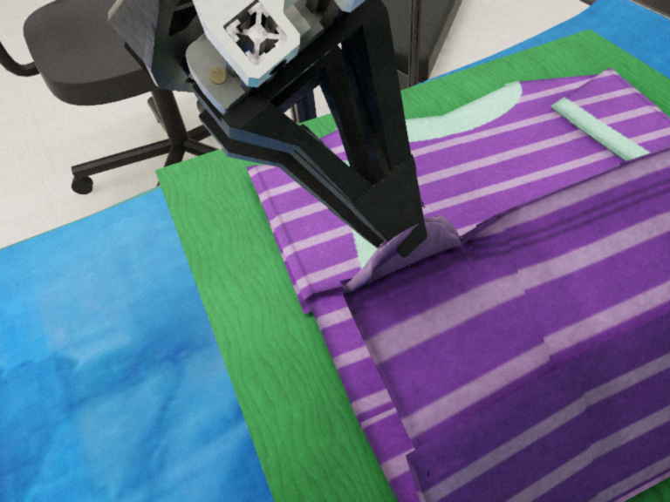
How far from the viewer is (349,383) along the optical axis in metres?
0.268

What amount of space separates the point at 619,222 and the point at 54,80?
1194 millimetres

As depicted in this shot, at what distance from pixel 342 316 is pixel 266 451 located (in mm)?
78

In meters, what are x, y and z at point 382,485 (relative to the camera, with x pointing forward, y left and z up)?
(0.240, -0.021, -0.104)

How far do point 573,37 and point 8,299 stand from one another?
1.699ft

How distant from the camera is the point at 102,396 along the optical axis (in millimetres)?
373

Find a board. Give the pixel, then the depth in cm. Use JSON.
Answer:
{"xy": [227, 205], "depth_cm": 36.3}

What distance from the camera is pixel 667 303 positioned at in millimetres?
211

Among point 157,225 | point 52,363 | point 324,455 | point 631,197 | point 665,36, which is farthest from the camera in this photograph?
point 665,36

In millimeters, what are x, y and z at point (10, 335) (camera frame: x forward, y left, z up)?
(413, 241, -63)

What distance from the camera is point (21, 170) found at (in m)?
1.722

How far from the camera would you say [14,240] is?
59.95 inches

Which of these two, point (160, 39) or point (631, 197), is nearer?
point (160, 39)

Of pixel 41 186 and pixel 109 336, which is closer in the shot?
pixel 109 336

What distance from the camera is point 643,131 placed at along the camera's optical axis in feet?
1.204

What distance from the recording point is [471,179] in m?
0.355

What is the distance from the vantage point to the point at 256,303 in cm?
30.9

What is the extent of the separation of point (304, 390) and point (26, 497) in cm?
19.7
